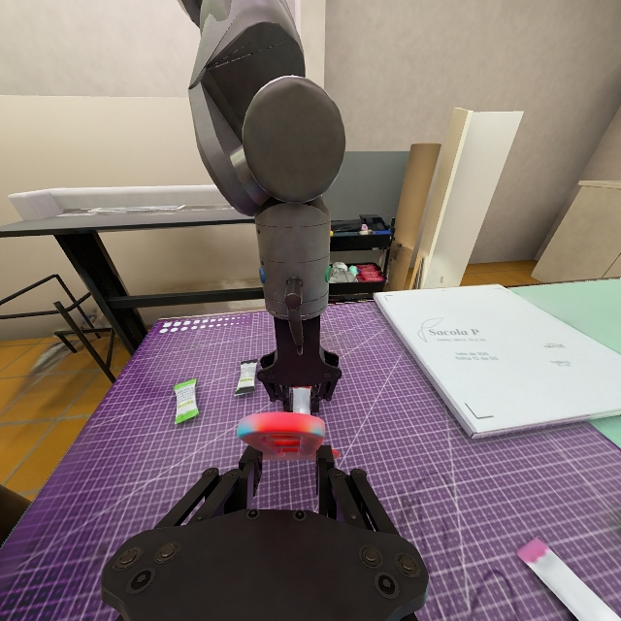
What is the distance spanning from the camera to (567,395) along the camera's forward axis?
0.282 meters

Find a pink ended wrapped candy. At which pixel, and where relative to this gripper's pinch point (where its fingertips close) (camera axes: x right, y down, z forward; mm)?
(550, 571), offset (189, 104, 31)

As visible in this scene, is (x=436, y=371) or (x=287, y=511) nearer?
(x=287, y=511)

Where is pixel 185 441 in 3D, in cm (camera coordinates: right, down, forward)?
(-14.1, 14.8, 25.7)

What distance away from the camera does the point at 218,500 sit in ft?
0.300

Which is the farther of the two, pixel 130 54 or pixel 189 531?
pixel 130 54

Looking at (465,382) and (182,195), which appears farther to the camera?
(182,195)

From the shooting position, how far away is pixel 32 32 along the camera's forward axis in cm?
90.7

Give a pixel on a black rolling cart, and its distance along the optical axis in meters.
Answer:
(369, 233), 1.190 meters

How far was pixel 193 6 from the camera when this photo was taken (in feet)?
0.625

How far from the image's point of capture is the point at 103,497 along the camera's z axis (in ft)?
0.703

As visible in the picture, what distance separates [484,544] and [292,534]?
22.2 cm

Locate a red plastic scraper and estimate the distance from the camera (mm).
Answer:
[285,436], 104 mm

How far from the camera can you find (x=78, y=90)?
1.009 m

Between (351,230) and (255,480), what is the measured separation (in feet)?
4.223

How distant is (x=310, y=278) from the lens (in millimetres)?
170

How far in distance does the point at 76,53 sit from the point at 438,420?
1791mm

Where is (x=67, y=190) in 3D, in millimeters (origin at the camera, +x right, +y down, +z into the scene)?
(-897, -442, 837)

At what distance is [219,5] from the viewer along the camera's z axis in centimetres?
13.8

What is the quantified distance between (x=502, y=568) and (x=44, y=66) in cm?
193.7
